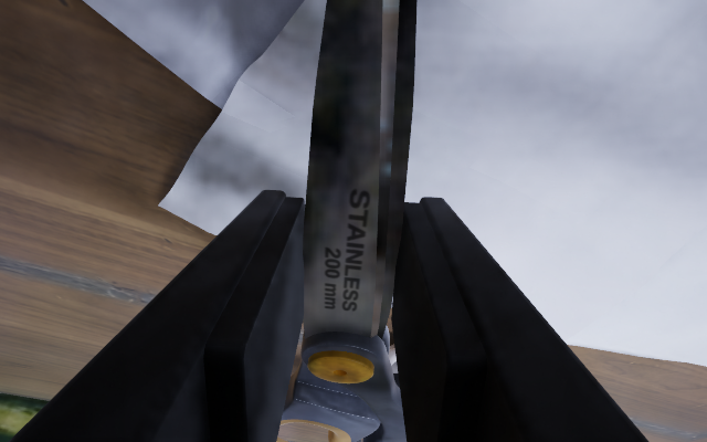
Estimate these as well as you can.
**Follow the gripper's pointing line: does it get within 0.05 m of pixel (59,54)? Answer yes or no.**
No

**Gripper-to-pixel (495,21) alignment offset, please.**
0.035 m right and 0.042 m up

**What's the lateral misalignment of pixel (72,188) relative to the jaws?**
0.137 m left

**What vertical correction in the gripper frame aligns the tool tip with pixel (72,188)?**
0.025 m down

